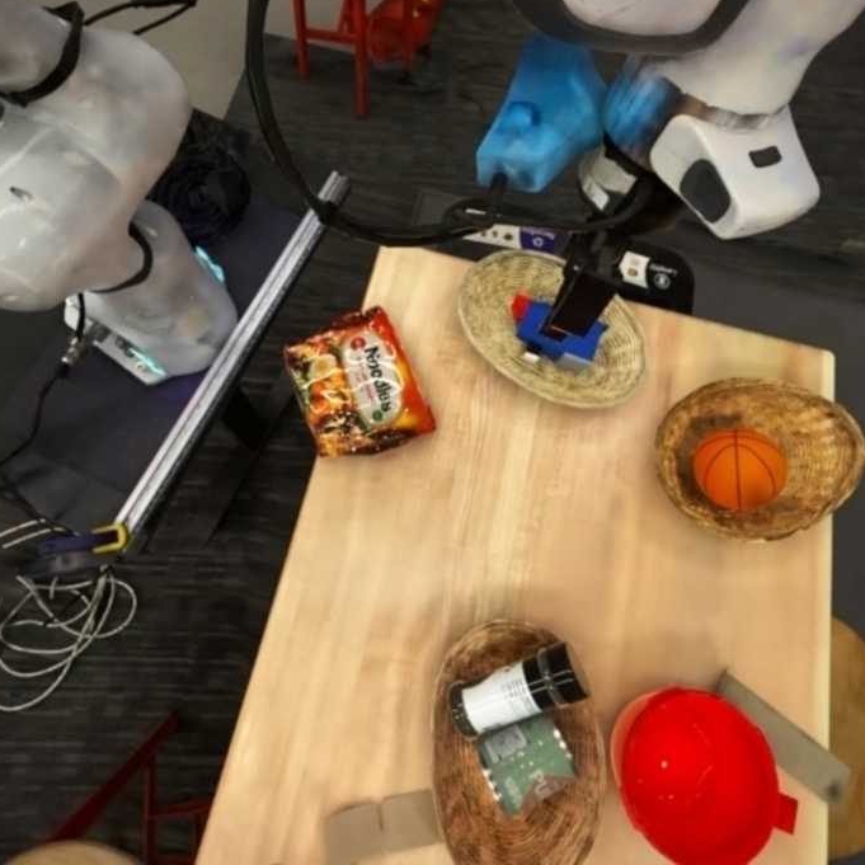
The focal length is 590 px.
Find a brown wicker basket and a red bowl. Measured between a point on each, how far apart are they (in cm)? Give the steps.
Brown wicker basket: pixel (668, 432), depth: about 63.3 cm
Red bowl: pixel (680, 736), depth: about 60.0 cm
Difference across the image: about 30.5 cm
Depth difference = 63.3 - 60.0 = 3.3 cm
Distance = sqrt(difference across the image^2 + depth difference^2) = sqrt(30.5^2 + 3.3^2) = 30.7 cm
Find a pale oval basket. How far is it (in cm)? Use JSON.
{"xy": [468, 319], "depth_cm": 68.7}
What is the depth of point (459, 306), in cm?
67.7
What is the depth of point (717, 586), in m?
0.65
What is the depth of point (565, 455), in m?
0.69
